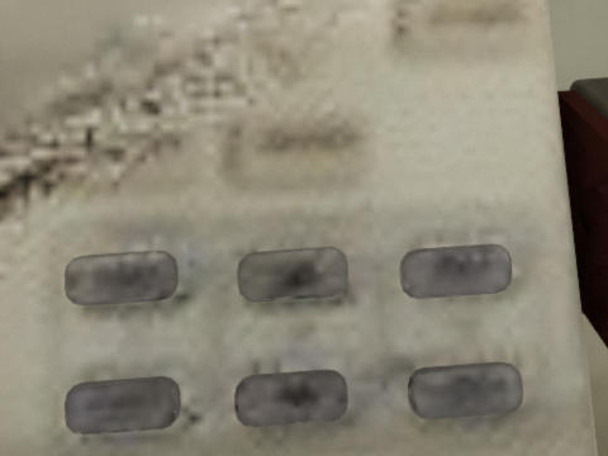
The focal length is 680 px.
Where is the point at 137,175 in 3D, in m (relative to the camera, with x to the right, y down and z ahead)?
(-0.015, -0.005, 0.060)

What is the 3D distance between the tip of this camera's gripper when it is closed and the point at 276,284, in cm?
1.7

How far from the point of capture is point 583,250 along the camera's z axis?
2.51 inches

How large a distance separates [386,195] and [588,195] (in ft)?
0.060

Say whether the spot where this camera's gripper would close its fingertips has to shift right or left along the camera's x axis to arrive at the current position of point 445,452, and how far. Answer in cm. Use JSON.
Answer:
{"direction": "right", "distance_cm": 1.6}

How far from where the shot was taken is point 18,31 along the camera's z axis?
6.1cm

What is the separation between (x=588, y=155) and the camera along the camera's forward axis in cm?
6.1

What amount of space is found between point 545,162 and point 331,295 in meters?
0.023

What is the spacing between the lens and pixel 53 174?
0.195ft

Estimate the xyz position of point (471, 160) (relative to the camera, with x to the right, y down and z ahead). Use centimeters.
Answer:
(1.5, -0.6, 6.1)

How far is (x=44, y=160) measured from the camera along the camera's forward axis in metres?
0.060

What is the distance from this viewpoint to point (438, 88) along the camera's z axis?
2.44 inches

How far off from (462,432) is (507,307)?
1.1 cm

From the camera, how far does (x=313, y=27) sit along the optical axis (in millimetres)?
62

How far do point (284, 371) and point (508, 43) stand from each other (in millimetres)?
36

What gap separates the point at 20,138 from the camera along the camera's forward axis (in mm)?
60

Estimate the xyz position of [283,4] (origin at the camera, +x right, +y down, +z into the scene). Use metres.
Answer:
(-0.002, -0.021, 0.063)

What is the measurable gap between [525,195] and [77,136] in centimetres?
4.0

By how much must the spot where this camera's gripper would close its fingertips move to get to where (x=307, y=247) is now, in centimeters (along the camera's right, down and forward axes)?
(0.5, 0.6, -1.2)

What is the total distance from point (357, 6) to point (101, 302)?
3.5 centimetres

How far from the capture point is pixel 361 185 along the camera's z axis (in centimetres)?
6.0
